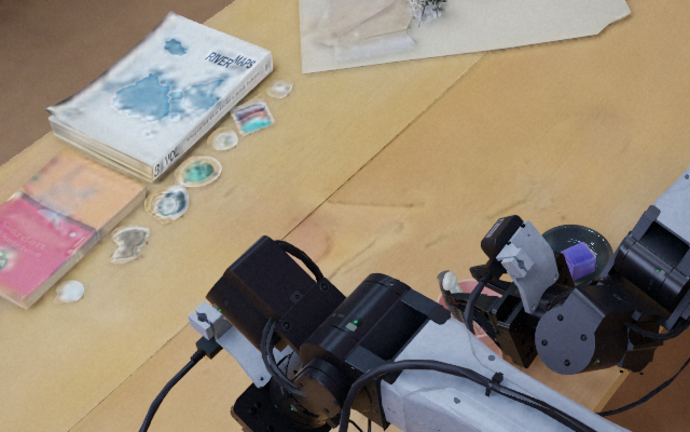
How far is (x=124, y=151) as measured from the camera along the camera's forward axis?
1.313 metres

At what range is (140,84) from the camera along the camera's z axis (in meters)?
1.414

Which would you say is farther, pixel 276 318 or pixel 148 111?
pixel 148 111

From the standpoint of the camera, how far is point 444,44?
4.738ft

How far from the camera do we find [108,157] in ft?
4.410

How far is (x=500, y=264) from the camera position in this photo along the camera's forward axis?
33.99 inches

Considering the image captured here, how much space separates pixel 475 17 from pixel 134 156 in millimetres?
574

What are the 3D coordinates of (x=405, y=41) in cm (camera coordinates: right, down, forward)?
(9.4, -26.8, 145.1)

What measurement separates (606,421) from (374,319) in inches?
5.69

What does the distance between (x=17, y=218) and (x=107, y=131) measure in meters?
0.177

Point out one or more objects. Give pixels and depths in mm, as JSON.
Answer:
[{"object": "grey sticker", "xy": [121, 240], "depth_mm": 1247}, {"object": "green sticker", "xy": [199, 166], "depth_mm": 1325}, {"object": "white book", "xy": [169, 73], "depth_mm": 1424}, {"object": "white sticker", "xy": [286, 84], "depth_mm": 1425}]

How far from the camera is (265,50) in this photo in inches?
56.59

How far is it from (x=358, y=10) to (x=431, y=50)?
0.154 meters

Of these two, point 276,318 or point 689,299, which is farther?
point 689,299

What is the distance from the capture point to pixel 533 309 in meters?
0.878

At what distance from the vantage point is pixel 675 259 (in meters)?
0.797

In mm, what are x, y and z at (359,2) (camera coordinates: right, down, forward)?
(24, -345, 1528)

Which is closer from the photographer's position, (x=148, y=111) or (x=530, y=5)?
(x=148, y=111)
